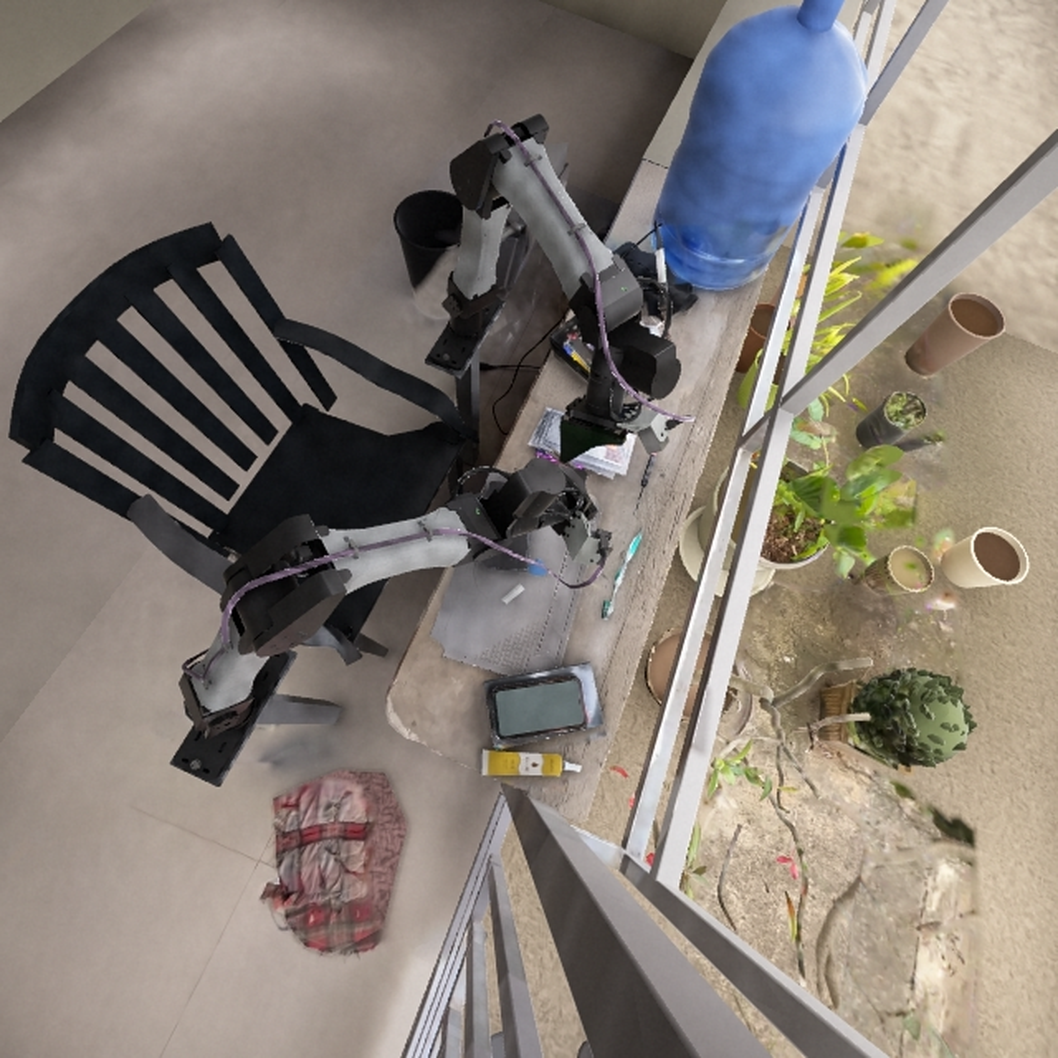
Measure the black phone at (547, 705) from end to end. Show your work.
Actual size ~ 14.7 cm
Opposite edges: (492, 714), (584, 700)
Size in pixels = sqrt((584 - 492)**2 + (714 - 700)**2) = 93 px
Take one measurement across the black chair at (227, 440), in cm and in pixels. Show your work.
Actual size ~ 48.8 cm
Opposite edges: (152, 542), (312, 325)
Size in pixels = sqrt((312 - 152)**2 + (542 - 325)**2) = 270 px
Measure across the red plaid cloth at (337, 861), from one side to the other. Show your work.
Actual size ~ 28.0 cm
Opposite edges: (276, 853), (396, 869)
Size in pixels = sqrt((396 - 276)**2 + (869 - 853)**2) = 121 px
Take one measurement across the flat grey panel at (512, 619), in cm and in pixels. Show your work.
Actual size ~ 22.1 cm
Opposite edges: (443, 601), (568, 634)
Size in pixels = sqrt((568 - 443)**2 + (634 - 601)**2) = 129 px
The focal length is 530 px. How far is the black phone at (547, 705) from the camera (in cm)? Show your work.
Depth = focal length * actual size / size in pixels = 530 * 14.7 / 93 = 83.8 cm
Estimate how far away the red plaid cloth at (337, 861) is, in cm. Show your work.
Depth = focal length * actual size / size in pixels = 530 * 28.0 / 121 = 122.6 cm
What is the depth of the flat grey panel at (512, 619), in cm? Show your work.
Depth = focal length * actual size / size in pixels = 530 * 22.1 / 129 = 90.8 cm
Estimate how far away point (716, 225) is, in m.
1.046
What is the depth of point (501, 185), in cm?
66.5
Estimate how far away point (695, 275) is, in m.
1.161
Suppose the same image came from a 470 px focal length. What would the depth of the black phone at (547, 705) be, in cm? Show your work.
Depth = focal length * actual size / size in pixels = 470 * 14.7 / 93 = 74.3 cm
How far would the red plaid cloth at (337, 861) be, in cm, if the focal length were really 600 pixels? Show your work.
Depth = focal length * actual size / size in pixels = 600 * 28.0 / 121 = 138.8 cm
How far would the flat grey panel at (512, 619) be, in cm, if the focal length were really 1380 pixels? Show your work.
Depth = focal length * actual size / size in pixels = 1380 * 22.1 / 129 = 236.4 cm
